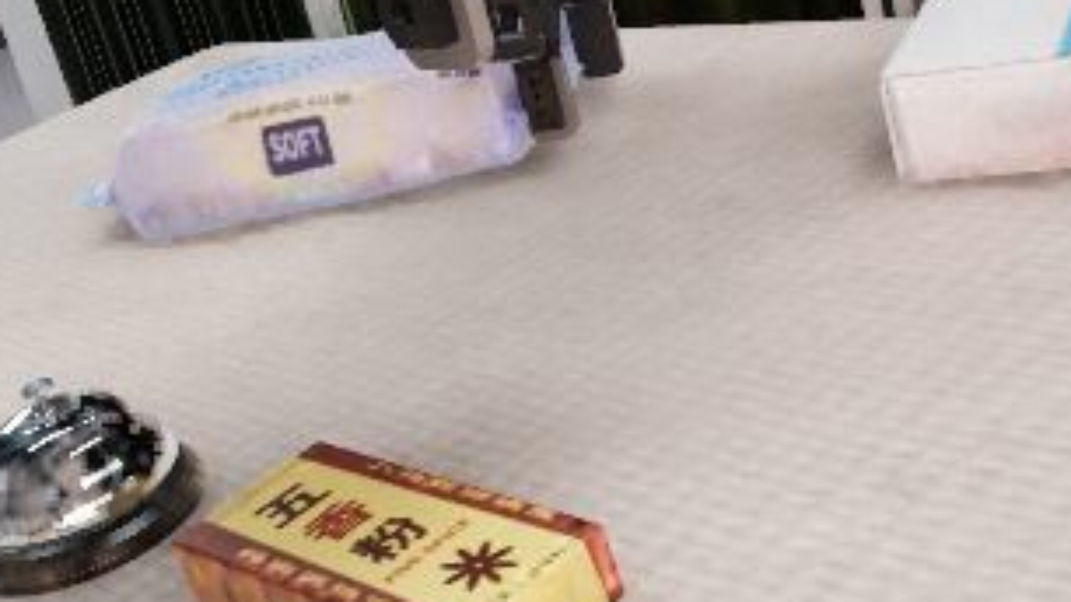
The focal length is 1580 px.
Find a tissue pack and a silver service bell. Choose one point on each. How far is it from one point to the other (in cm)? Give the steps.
Tissue pack: pixel (309, 131), depth ≈ 72.4 cm
Silver service bell: pixel (50, 474), depth ≈ 47.6 cm
Offset in the image plane ≈ 12.5 cm
Depth offset = 72.4 - 47.6 = 24.8 cm
Distance = √(offset in the image plane² + depth offset²) = √(12.5² + 24.8²) = 27.8 cm
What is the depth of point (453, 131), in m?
0.709
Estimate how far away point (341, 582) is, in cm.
39.0
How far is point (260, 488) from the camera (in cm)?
44.9
